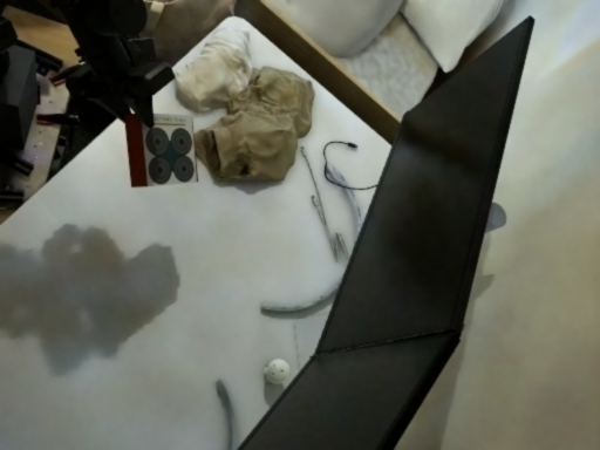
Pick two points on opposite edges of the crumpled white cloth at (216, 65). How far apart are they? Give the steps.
Actual span ≈ 12.9 cm
Edge pixels: (201, 51), (242, 91)
Apparent span = √((242 − 201)² + (91 − 51)²) = 57 px
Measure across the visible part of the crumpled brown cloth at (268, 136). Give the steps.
Actual span ≈ 21.3 cm
Edge pixels: (228, 100), (295, 160)
Apparent span = √((295 − 228)² + (160 − 100)²) = 90 px
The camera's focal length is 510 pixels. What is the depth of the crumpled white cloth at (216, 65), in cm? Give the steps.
Depth = focal length × actual span / apparent span = 510 × 12.9 / 57 = 115.4 cm
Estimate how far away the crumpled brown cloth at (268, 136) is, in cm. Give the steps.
Depth = focal length × actual span / apparent span = 510 × 21.3 / 90 = 120.7 cm
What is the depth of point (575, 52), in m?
1.347
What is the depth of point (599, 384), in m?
0.592
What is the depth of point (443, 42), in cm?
205.8
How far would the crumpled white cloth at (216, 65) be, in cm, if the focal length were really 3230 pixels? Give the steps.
Depth = focal length × actual span / apparent span = 3230 × 12.9 / 57 = 731.0 cm
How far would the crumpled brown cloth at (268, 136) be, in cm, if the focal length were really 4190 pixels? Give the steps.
Depth = focal length × actual span / apparent span = 4190 × 21.3 / 90 = 991.6 cm
